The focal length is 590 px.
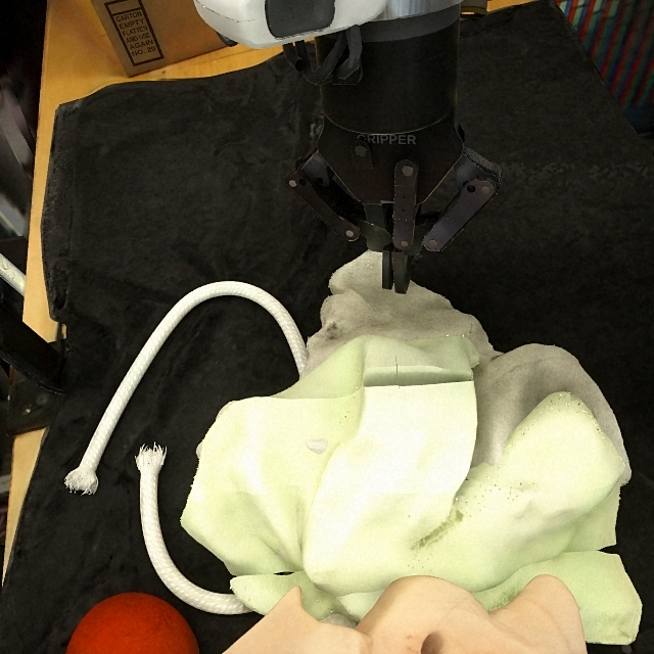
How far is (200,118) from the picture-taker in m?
0.626

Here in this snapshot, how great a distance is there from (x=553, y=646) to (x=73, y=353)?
0.404 metres

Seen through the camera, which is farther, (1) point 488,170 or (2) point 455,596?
(1) point 488,170

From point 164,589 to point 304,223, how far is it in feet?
1.054

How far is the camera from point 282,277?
521mm

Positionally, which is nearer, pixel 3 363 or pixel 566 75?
pixel 566 75

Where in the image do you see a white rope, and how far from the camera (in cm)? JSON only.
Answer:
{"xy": [115, 408], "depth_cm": 46.6}

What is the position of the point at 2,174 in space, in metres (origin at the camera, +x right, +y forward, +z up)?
(-0.774, 1.395, 0.364)

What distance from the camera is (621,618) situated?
13.28 inches

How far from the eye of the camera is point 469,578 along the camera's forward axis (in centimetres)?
33.5

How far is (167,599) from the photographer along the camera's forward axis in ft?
1.322

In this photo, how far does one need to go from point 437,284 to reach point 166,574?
0.308 meters

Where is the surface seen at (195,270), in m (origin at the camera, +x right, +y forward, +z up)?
(-0.121, 0.537, 0.052)

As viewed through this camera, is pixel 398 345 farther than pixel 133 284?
No

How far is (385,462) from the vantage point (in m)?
0.343

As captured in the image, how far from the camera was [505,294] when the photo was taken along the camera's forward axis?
490mm

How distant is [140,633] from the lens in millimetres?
337

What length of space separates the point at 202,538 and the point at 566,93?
0.538 metres
